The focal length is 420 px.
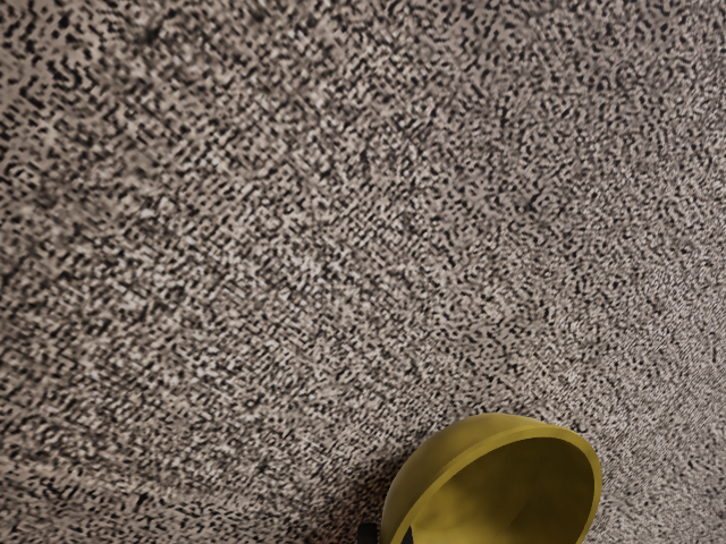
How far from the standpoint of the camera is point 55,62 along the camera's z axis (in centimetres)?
11.4

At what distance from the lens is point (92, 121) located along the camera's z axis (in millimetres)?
121

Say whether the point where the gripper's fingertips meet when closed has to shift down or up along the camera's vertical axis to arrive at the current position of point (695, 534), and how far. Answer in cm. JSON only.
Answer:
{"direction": "down", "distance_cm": 8.5}

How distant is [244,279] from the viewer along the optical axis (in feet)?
0.489

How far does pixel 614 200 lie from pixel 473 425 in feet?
0.395

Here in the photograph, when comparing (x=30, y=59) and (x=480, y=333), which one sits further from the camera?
(x=480, y=333)

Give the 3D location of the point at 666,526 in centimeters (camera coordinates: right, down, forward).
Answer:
(21.4, 18.0, 29.9)

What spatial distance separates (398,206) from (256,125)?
5.8 cm

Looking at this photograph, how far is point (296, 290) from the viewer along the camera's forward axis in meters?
0.156

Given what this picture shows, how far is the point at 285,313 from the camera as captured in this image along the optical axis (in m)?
0.158

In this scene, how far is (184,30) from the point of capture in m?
0.122

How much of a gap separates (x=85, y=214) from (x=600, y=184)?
0.199 metres

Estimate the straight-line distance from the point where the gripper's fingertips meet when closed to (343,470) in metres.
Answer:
0.031

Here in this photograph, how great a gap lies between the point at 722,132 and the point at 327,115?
0.636 ft

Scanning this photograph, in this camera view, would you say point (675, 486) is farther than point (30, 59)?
Yes

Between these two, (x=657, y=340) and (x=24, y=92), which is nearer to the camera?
(x=24, y=92)

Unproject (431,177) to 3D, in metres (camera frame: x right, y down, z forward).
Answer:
(0.026, -0.036, 0.161)

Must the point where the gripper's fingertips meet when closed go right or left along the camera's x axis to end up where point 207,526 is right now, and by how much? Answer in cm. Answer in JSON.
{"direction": "left", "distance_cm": 7.3}

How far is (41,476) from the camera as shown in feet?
0.480

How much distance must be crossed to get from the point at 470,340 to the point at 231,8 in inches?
6.04

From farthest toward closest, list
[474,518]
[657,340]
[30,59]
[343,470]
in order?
[657,340] > [474,518] > [343,470] > [30,59]

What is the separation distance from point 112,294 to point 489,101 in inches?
5.83

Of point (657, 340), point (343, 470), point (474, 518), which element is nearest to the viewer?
point (343, 470)

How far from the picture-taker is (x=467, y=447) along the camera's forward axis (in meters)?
0.154

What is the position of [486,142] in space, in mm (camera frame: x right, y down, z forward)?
(47, -50, 164)

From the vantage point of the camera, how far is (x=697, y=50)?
18.3 centimetres

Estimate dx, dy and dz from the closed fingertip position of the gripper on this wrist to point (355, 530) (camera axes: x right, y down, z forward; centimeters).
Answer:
(-1.2, 1.2, 2.6)
